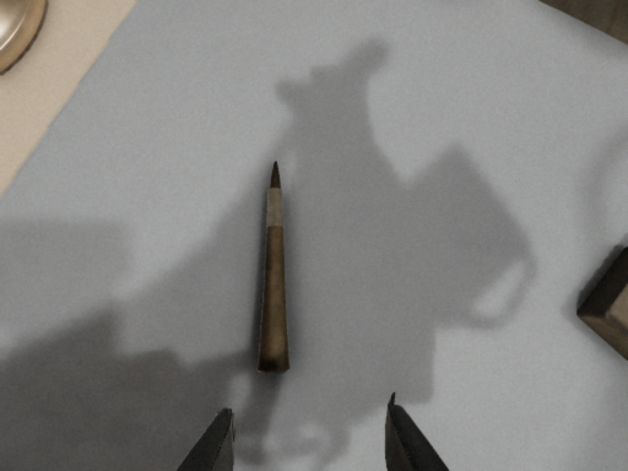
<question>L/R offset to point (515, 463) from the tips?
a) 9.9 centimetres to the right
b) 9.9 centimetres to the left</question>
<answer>a)</answer>
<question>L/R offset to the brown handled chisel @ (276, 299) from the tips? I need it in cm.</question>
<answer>1.7 centimetres to the left</answer>
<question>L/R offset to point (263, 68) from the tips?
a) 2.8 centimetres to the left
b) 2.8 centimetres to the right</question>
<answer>a)</answer>
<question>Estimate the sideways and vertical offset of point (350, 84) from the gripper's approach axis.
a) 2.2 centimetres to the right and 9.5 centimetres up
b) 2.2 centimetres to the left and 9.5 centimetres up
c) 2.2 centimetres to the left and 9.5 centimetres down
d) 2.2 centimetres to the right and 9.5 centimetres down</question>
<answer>a)</answer>
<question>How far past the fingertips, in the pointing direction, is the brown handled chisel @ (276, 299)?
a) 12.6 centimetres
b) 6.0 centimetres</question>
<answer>b)</answer>
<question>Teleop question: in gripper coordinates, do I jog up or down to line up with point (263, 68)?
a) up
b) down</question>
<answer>a)</answer>
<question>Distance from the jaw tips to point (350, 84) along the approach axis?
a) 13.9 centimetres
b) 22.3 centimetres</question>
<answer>a)</answer>
